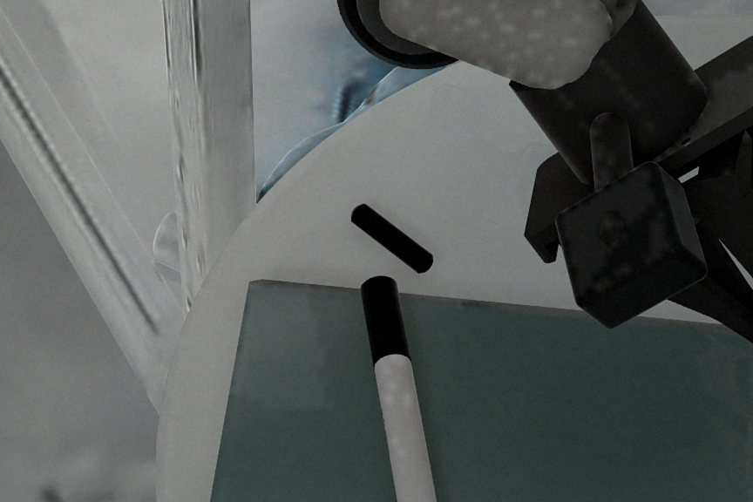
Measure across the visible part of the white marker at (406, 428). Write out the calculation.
Actual size ≈ 1.5 cm
Opposite edges: (385, 433), (422, 426)
Size in pixels = sqrt((422 - 385)^2 + (433 - 426)^2) = 38 px
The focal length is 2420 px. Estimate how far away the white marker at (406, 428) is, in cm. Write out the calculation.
Distance from the camera = focal length * actual size / size in pixels = 2420 * 1.5 / 38 = 95.5 cm
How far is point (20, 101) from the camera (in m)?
1.77
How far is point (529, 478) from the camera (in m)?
0.95
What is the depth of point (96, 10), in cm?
182.7
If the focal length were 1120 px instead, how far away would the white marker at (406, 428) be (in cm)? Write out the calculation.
Distance from the camera = focal length * actual size / size in pixels = 1120 * 1.5 / 38 = 44.2 cm
